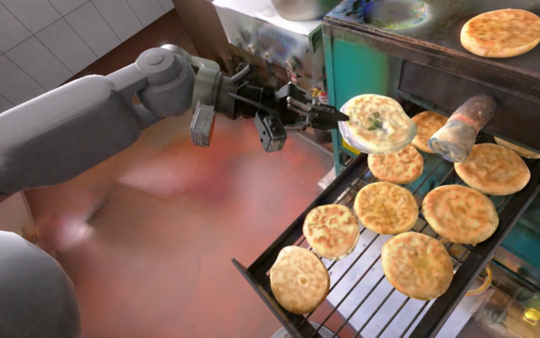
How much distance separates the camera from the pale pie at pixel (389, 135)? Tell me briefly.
Approximately 17.0 in.
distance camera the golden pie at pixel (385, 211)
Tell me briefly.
The golden pie at pixel (385, 211) sits about 21.7 in away.
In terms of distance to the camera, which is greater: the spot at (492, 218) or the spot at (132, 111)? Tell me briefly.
The spot at (492, 218), I'd say.
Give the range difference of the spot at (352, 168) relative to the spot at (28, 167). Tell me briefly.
About 12.5 in further away.
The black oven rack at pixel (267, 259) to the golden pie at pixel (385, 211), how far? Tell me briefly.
About 10.6 in, straight-line.
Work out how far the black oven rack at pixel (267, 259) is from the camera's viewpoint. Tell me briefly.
It's roughly 23.1 in from the lens.
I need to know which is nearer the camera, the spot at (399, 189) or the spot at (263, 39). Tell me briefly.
Looks like the spot at (399, 189).
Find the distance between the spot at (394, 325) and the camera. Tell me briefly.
40.1 in from the camera.
